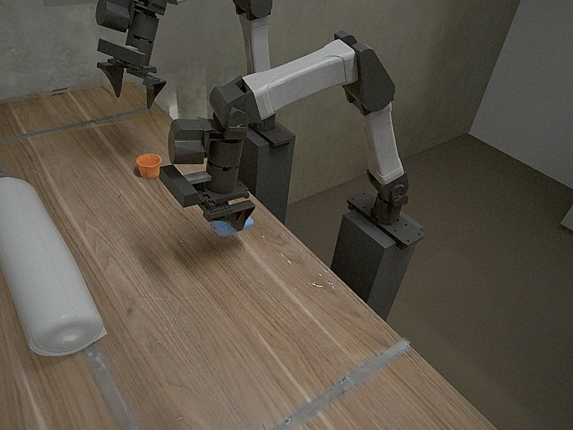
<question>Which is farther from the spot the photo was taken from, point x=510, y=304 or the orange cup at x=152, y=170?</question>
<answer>Point x=510, y=304 is deeper.</answer>
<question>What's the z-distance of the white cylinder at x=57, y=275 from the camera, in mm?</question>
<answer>The depth is 702 mm.</answer>
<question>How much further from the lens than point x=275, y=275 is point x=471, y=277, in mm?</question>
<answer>Just about 1287 mm.</answer>
